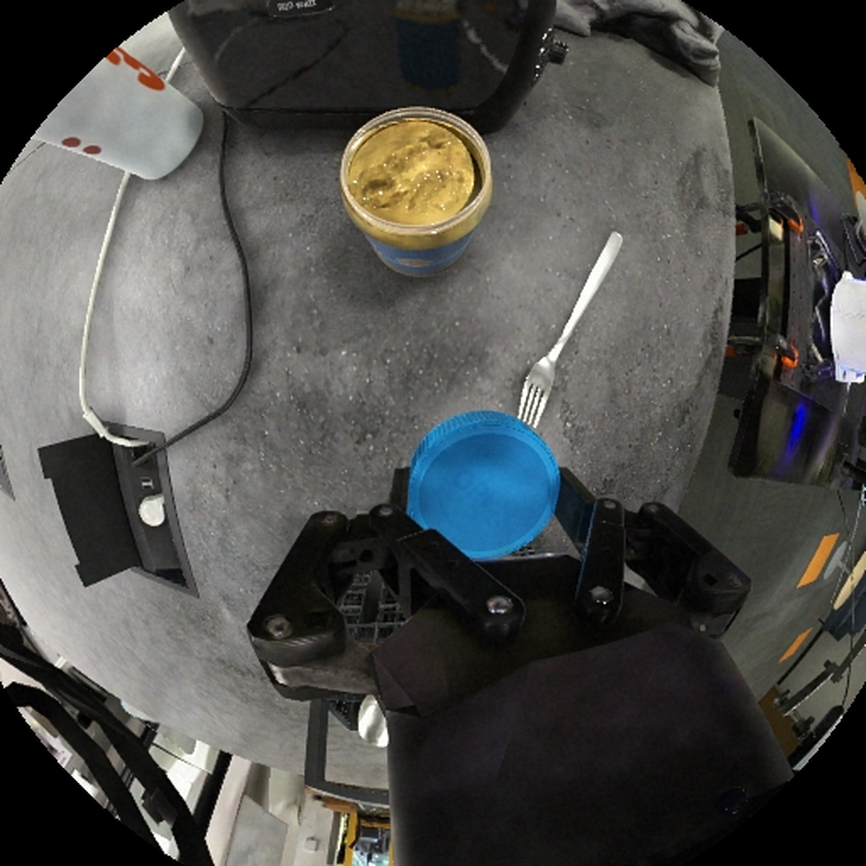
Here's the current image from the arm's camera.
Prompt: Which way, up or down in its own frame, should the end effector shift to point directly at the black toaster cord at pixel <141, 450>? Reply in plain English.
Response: The gripper should go down.

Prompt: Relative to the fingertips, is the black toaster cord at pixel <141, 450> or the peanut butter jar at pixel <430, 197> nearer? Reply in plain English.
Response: closer: the peanut butter jar

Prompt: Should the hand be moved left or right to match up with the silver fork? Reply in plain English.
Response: Right, I think.

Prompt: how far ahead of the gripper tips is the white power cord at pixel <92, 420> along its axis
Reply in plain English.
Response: 9.2 cm forward.

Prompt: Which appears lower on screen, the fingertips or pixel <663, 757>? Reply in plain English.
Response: In the 2D image, pixel <663, 757> appears lower than the fingertips.

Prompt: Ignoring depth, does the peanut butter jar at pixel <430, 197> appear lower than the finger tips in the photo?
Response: No.

